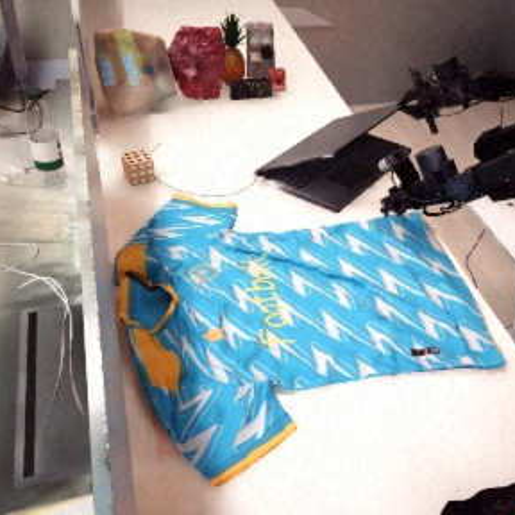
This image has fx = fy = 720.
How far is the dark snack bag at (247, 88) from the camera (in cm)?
207.4
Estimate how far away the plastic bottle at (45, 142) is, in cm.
165.5
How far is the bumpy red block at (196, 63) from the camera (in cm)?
204.0
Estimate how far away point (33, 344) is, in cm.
124.8
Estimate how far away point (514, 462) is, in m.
1.124
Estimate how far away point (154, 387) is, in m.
1.147
